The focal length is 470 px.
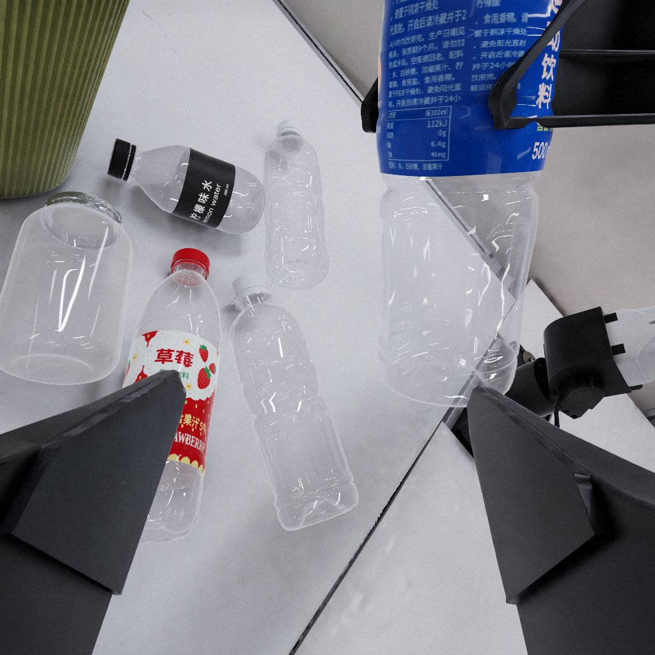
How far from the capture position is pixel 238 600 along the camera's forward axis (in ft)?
1.086

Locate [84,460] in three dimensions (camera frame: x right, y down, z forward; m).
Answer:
(-0.049, 0.027, 0.096)

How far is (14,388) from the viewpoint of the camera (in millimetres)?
313

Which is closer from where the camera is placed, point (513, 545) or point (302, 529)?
point (513, 545)

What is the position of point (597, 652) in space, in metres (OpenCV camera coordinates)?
(0.046, 0.056, 0.081)

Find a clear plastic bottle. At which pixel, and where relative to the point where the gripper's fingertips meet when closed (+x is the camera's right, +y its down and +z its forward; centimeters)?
(288,235), offset (-3.5, -10.0, 29.7)

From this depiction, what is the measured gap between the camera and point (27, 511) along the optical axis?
80mm

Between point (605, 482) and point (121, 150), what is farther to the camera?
point (121, 150)

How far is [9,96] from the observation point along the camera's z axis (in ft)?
0.935

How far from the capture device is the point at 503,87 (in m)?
0.149

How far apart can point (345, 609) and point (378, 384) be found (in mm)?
211

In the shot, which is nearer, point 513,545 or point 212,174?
point 513,545

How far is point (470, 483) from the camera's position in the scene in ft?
1.648

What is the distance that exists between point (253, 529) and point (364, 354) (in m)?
0.216

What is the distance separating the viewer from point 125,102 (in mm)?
477

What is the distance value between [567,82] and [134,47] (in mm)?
511

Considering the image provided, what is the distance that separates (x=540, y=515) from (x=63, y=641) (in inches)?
4.02

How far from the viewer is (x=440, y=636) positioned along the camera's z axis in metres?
0.402
